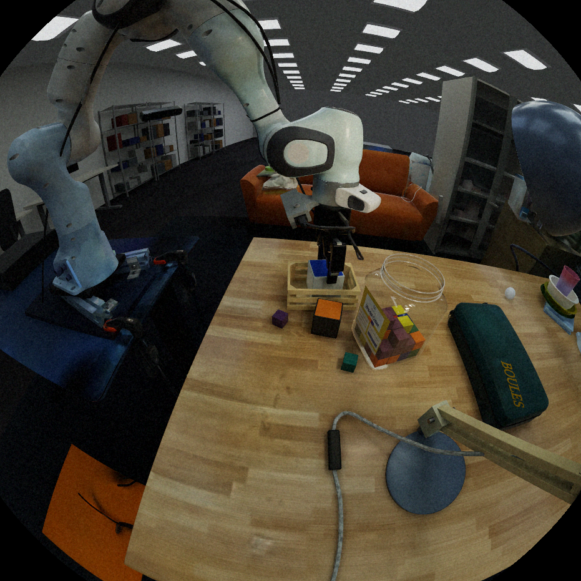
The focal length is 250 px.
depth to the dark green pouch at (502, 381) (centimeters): 31
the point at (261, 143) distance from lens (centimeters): 40
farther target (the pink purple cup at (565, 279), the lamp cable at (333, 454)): pink purple cup
